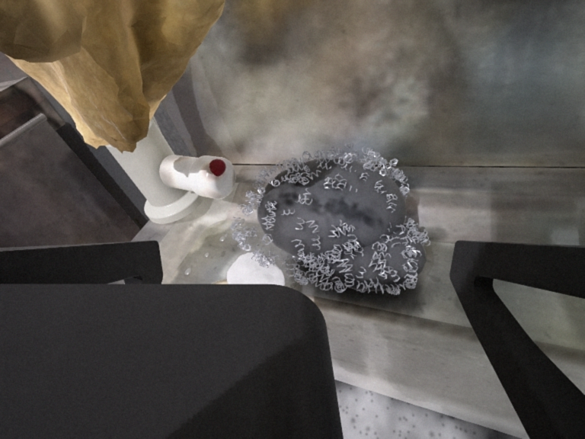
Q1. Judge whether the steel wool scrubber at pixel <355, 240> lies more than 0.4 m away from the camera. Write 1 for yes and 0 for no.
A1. 0

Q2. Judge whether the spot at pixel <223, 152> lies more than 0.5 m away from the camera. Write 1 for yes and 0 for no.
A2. 0

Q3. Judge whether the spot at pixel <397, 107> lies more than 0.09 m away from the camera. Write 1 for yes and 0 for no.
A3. 1

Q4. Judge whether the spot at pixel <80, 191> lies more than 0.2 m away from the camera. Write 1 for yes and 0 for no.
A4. 1

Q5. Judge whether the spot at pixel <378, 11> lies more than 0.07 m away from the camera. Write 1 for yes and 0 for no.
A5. 1

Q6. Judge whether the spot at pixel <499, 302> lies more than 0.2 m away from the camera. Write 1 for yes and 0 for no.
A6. 0

